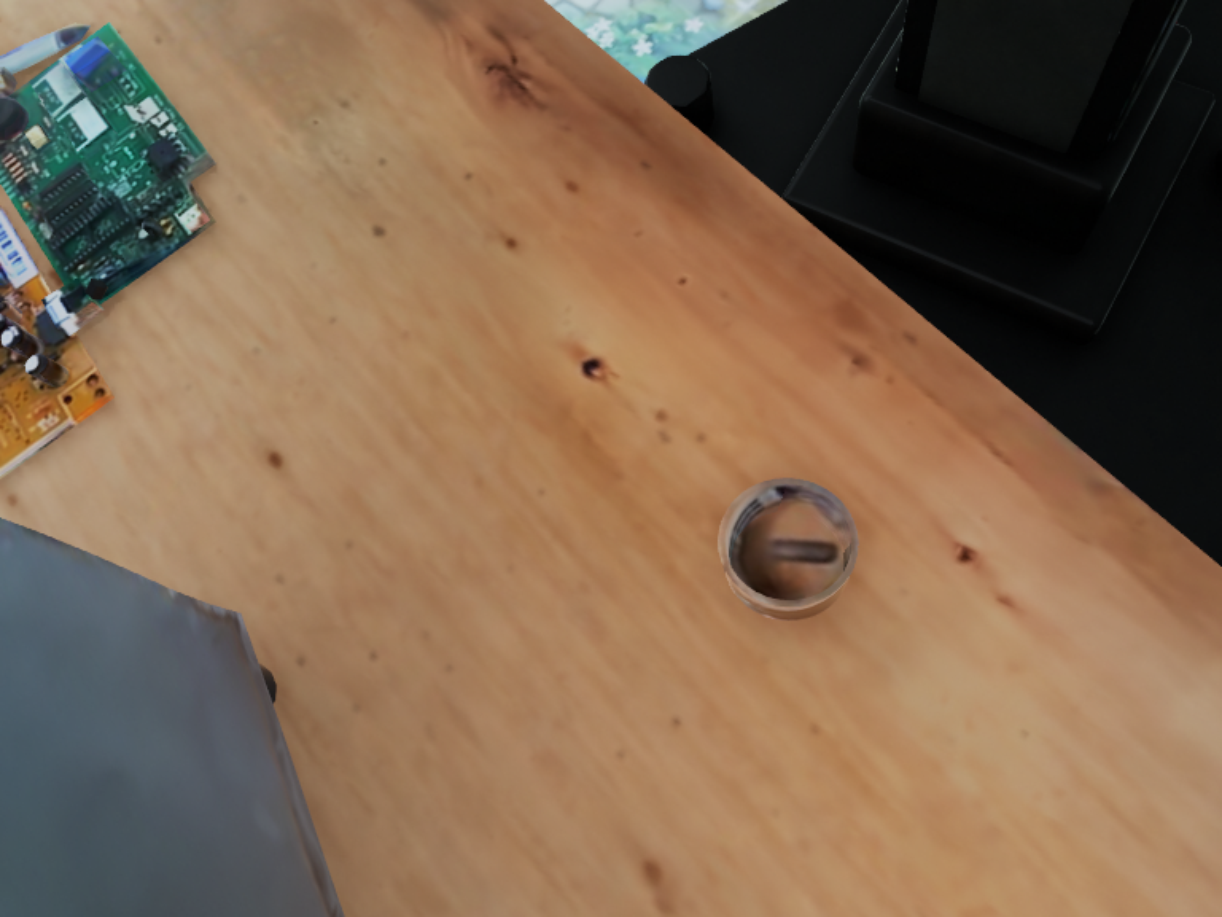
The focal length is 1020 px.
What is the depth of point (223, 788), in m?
0.258
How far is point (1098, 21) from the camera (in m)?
0.564
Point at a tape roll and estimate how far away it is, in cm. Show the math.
Location: (777, 556)
Endpoints: (754, 611), (817, 484)
Apparent span = √((817 − 754)² + (611 − 484)²) = 142 px
Physical span ≈ 4.5 cm
Distance = focal length × physical span ÷ apparent span = 1020 × 4.5 ÷ 142 = 32.3 cm
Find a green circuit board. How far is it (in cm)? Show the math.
Location: (115, 222)
Endpoints: (24, 220), (177, 111)
Apparent span = √((177 − 24)² + (220 − 111)²) = 188 px
Physical span ≈ 7.9 cm
Distance = focal length × physical span ÷ apparent span = 1020 × 7.9 ÷ 188 = 42.9 cm
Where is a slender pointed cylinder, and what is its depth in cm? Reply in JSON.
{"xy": [42, 50], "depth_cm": 46.0}
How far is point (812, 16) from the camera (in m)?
0.866
